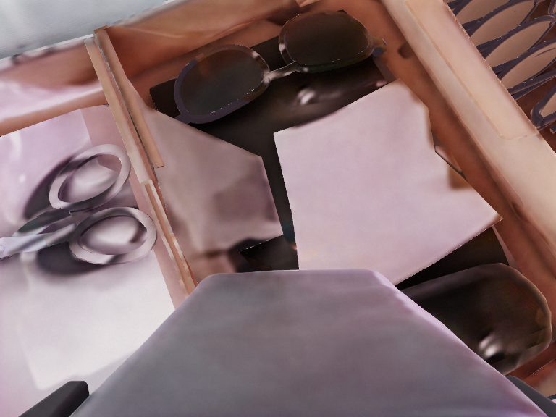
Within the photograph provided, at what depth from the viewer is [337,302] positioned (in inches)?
6.58

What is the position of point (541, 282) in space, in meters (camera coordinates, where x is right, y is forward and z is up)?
(0.149, 0.352, -0.042)

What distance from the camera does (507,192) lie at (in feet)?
1.189

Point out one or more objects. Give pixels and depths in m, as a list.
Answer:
- dark sunglasses (194,88): 0.362 m
- white papers (346,176): 0.334 m
- pinkish-brown flat sheet (197,180): 0.316 m
- cardboard box (537,243): 0.355 m
- scissors (63,210): 0.319 m

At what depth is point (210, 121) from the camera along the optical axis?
0.360 m

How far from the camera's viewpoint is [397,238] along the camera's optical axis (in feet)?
1.066

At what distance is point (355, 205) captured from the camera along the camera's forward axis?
329 millimetres

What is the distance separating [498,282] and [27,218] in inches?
9.46

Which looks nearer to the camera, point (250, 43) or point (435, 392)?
point (435, 392)

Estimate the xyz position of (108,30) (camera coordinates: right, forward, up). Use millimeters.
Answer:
(-93, 341, 98)

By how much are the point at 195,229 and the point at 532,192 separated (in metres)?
0.172

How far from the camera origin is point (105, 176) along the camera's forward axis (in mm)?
331

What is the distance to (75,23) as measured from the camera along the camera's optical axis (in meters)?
0.328

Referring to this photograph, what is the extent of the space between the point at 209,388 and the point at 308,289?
0.092 meters

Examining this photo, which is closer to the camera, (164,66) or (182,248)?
(182,248)

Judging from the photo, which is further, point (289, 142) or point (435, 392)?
point (289, 142)

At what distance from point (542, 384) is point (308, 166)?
0.157 m

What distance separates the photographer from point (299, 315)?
154mm
